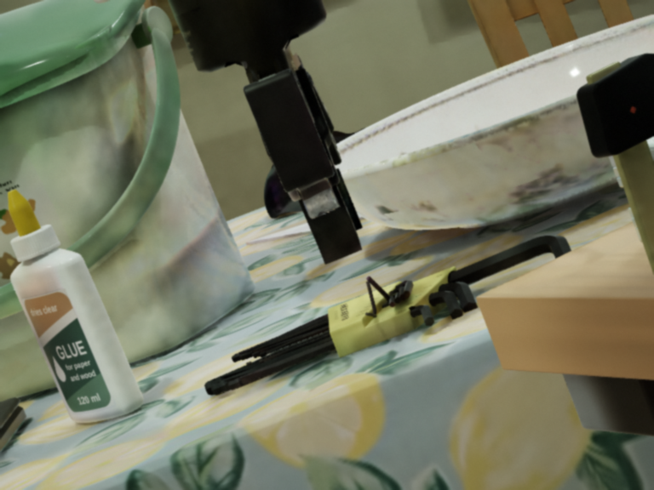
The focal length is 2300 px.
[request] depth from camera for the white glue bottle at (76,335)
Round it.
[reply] roughly 1.3 metres
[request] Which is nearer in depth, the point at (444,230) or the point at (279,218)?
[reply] the point at (444,230)
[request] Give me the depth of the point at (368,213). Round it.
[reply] roughly 1.5 metres
